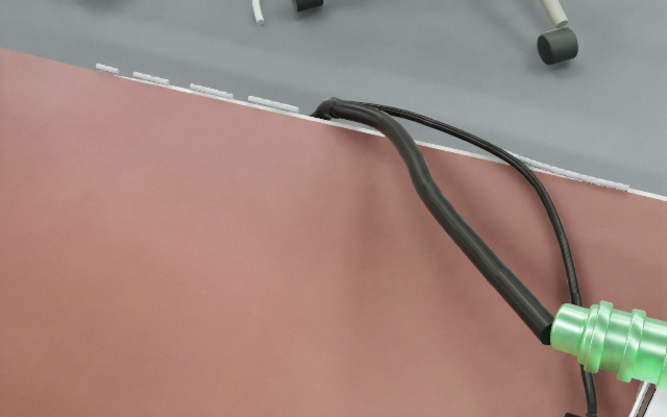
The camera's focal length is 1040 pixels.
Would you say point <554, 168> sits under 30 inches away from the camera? yes
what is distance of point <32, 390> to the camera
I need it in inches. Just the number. 18.6
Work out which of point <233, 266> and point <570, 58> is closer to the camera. point <233, 266>
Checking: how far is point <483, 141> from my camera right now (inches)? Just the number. 21.5
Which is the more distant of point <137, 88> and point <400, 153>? point <137, 88>
